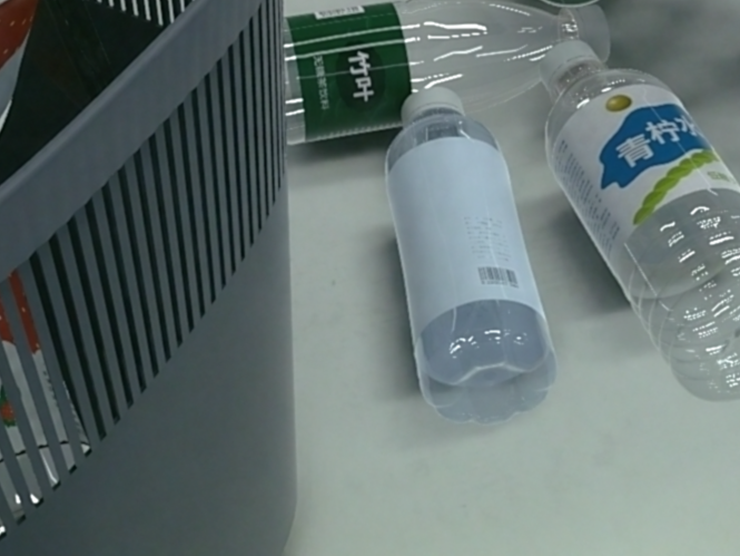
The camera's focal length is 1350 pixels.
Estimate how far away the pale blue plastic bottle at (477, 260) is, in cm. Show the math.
Physical size ≈ 5.4 cm
Edges: (405, 279), (525, 248)
Size in the image = sqrt((525 - 405)^2 + (279 - 248)^2) = 124 px
Distance from the camera = focal length * physical size / size in the image = 1350 * 5.4 / 124 = 58.8 cm
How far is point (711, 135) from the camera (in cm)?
69.5
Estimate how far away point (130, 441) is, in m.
0.35
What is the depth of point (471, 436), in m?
0.57
